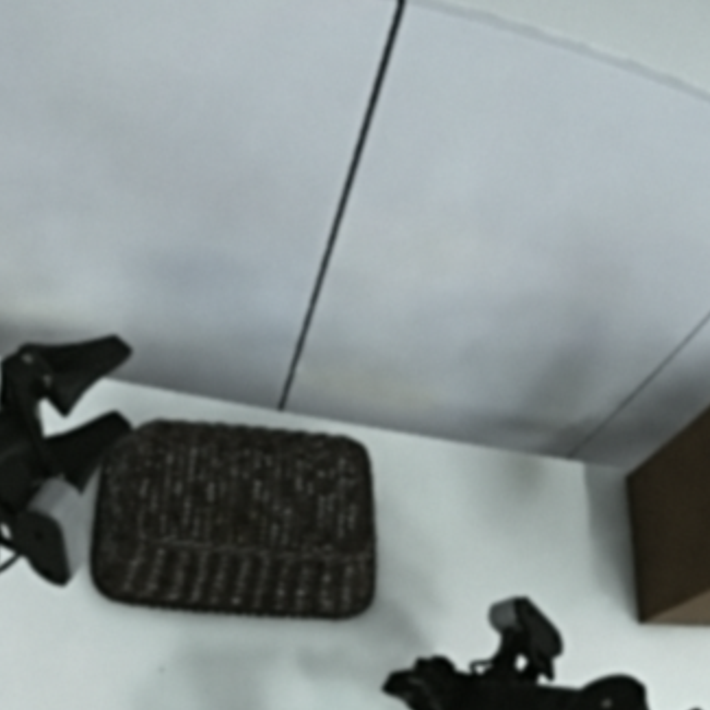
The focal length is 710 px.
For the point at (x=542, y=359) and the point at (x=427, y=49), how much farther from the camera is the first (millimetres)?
310 millimeters.
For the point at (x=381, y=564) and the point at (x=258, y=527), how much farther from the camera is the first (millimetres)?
119 millimeters.
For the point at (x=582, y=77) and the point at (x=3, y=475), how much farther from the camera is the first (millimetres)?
119 millimeters.
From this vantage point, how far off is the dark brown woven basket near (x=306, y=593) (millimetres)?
653 millimeters.
